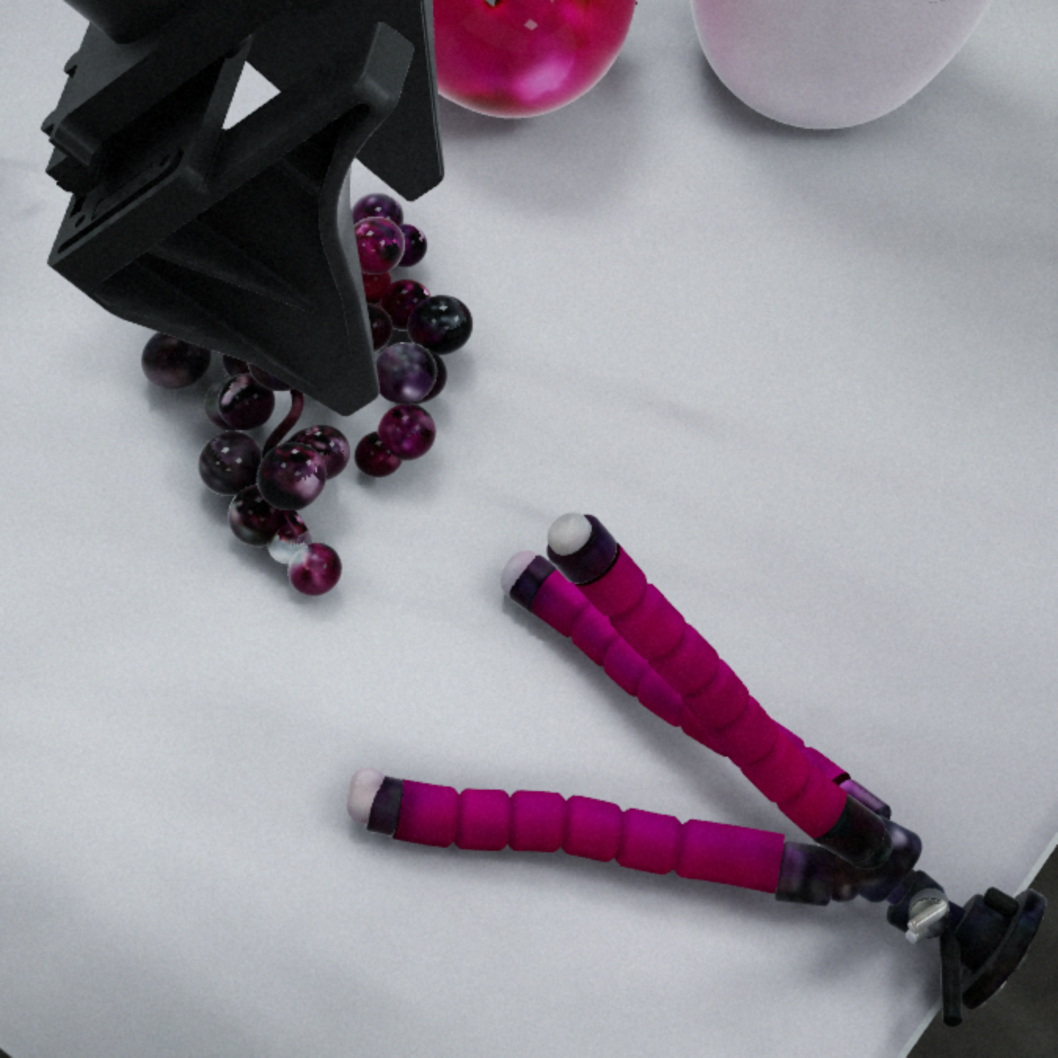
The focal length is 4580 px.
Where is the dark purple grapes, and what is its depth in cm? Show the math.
Location: (325, 456)
Opposite edges: (198, 470), (329, 479)
Size in pixels = √((329 - 198)² + (479 - 470)²) = 131 px
Physical size ≈ 3.7 cm
Distance = focal length · physical size / size in pixels = 4580 · 3.7 / 131 = 129.4 cm
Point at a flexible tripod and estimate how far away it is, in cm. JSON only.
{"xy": [591, 567], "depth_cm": 111.0}
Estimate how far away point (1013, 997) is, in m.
2.078
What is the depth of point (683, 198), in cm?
136.2
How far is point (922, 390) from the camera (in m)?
1.324
